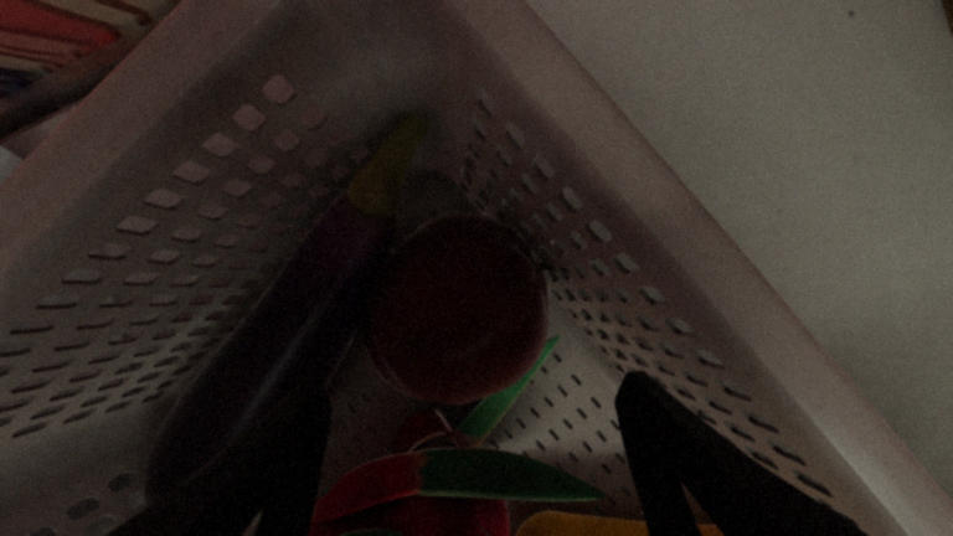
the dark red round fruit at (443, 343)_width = 6 centimetres.
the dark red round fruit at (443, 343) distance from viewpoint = 12 centimetres.
